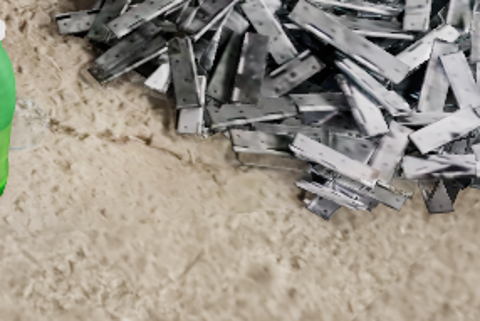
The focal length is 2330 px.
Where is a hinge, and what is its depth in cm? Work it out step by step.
Location: (126, 49)
Edges: (98, 67), (158, 26)
Size in the image = √((158 − 98)² + (67 − 26)²) = 73 px
Physical size ≈ 11.0 cm
Depth = focal length × physical size ÷ size in the image = 2330 × 11.0 ÷ 73 = 351.1 cm
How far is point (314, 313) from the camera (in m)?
3.11
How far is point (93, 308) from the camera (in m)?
3.08
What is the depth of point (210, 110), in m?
3.35
